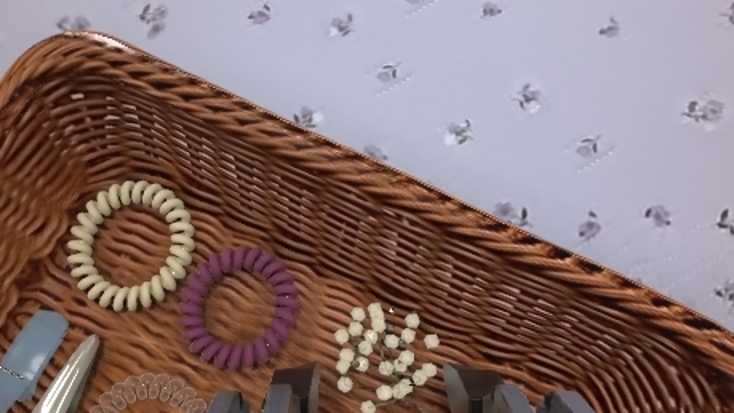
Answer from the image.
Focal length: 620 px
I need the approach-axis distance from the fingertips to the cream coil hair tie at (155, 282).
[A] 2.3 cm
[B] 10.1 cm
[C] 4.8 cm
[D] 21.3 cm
A

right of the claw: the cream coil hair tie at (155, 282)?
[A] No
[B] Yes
A

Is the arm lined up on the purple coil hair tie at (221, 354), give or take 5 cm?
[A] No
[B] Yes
A

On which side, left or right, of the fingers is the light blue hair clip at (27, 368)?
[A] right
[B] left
B

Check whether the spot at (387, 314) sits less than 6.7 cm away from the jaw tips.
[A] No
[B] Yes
B

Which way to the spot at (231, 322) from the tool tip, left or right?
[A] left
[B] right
A

